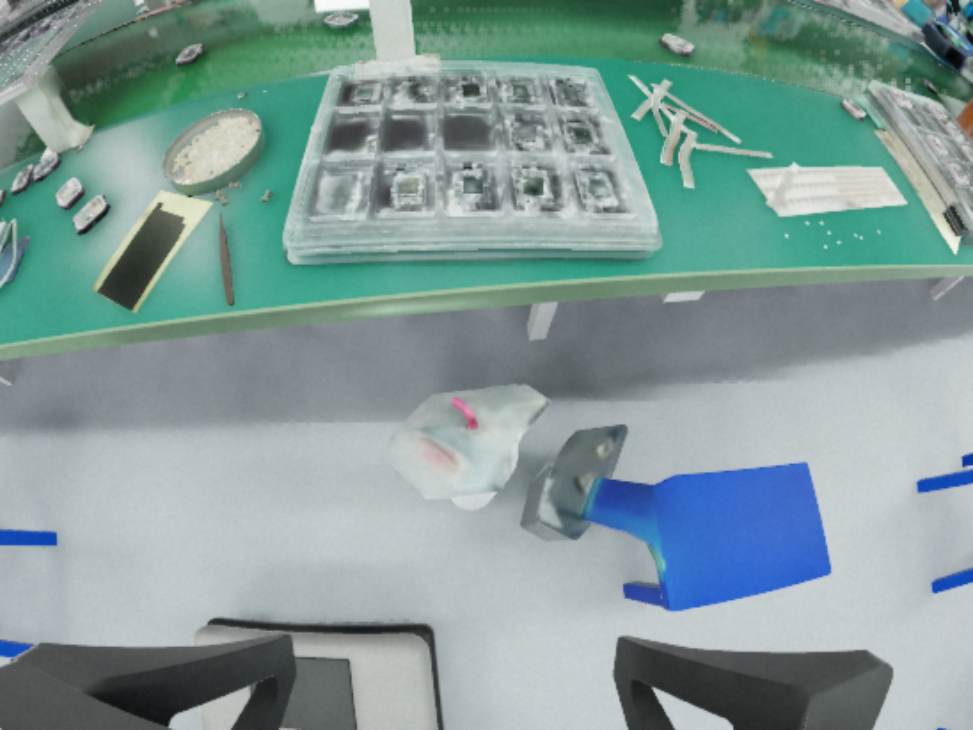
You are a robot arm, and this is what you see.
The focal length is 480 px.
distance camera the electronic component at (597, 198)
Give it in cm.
35.7
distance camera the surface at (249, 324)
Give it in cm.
36.7
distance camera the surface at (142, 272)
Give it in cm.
37.0
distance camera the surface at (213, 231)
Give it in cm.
39.0
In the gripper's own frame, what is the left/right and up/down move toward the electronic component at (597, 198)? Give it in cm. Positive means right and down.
11.0, -22.3
